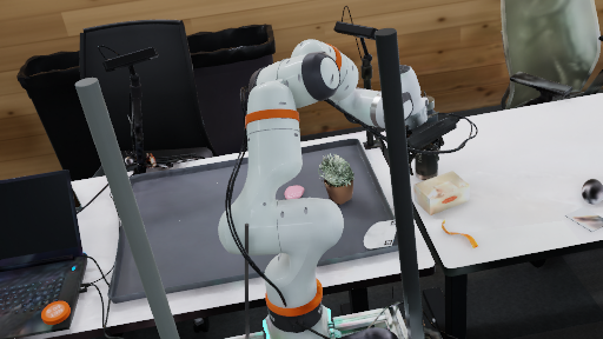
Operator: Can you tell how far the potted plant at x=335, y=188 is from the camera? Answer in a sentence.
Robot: From where the picture was taken, the potted plant at x=335, y=188 is about 193 cm away.
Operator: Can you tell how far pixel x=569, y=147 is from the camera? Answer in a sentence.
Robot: In camera coordinates, pixel x=569, y=147 has a depth of 210 cm.
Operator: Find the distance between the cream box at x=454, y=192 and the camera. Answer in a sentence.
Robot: The scene depth at the cream box at x=454, y=192 is 188 cm.
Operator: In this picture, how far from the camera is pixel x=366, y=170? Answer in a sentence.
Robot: From the lens, pixel x=366, y=170 is about 212 cm away.
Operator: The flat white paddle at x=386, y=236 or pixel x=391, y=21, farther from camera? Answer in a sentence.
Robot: Between the flat white paddle at x=386, y=236 and pixel x=391, y=21, the object deeper in the scene is pixel x=391, y=21.
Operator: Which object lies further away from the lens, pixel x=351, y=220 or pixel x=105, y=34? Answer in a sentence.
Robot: In this photo, of pixel x=351, y=220 and pixel x=105, y=34, the more distant one is pixel x=105, y=34.
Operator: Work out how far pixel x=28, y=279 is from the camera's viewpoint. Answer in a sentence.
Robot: From where the picture was taken, pixel x=28, y=279 is about 181 cm away.
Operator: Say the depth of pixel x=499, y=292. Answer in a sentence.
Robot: The camera is separated from pixel x=499, y=292 by 263 cm.
